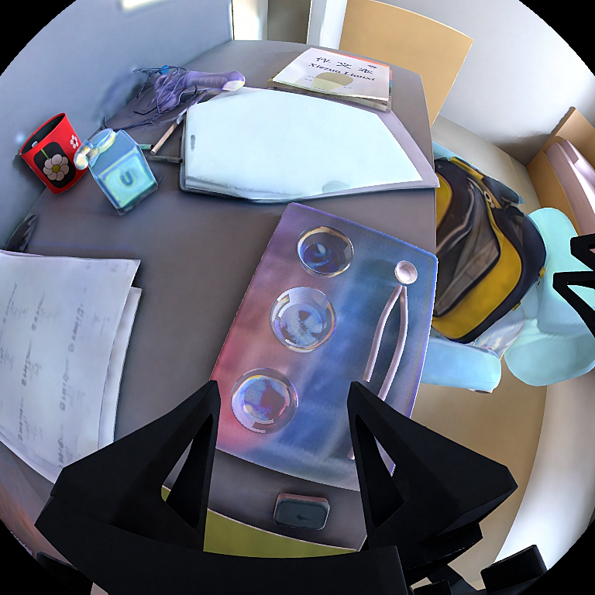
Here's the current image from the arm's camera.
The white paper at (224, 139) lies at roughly 25.4 cm from the camera.
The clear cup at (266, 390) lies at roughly 15.5 cm from the camera.
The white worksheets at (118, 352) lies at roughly 17.4 cm from the camera.
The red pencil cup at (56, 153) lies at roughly 18.5 cm from the camera.
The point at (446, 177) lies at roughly 45.9 cm from the camera.
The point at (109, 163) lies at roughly 16.9 cm from the camera.
